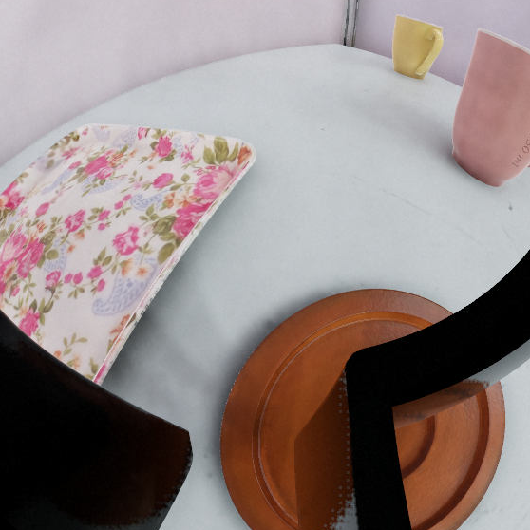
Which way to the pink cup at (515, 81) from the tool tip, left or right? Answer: Right, I think.
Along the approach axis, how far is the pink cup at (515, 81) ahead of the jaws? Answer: Around 1.2 inches to go.
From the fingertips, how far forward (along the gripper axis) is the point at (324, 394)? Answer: Still 1.0 inches.
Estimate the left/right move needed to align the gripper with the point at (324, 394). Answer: About 1.1 inches to the right.
